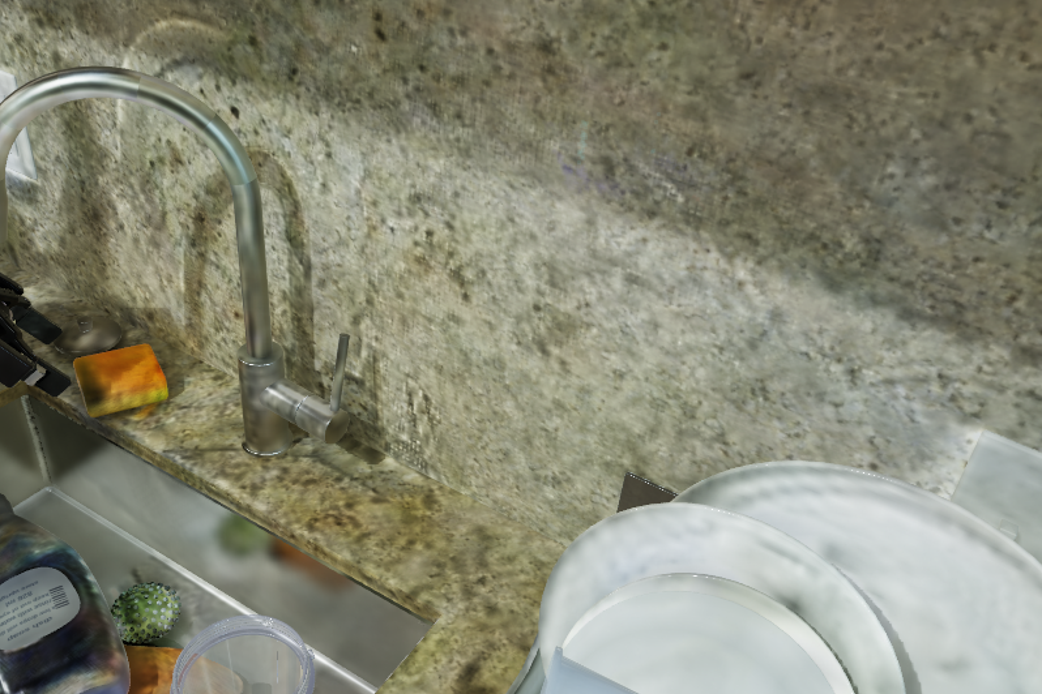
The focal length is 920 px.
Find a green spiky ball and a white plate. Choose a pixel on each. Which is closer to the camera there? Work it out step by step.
Green spiky ball: at (150, 620), depth ≈ 86.3 cm
White plate: at (797, 629), depth ≈ 51.0 cm
Comparison: 51.0 < 86.3
Closer: white plate
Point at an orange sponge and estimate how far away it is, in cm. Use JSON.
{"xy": [106, 389], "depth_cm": 89.7}
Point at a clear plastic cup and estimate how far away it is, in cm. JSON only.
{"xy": [235, 667], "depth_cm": 74.8}
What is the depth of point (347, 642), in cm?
84.1
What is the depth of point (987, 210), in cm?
50.5
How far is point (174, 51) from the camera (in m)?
0.793
